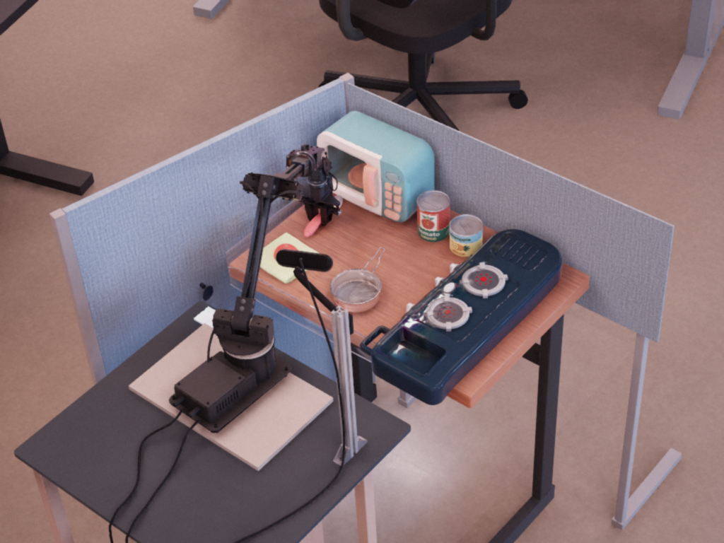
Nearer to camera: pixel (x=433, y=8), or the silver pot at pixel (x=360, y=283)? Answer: silver pot at pixel (x=360, y=283)
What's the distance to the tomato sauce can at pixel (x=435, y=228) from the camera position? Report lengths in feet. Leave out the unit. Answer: 9.4
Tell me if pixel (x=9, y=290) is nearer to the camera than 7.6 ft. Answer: no
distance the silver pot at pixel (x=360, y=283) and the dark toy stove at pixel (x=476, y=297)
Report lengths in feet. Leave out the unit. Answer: 0.8
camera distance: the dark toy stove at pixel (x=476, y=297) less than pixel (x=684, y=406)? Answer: yes
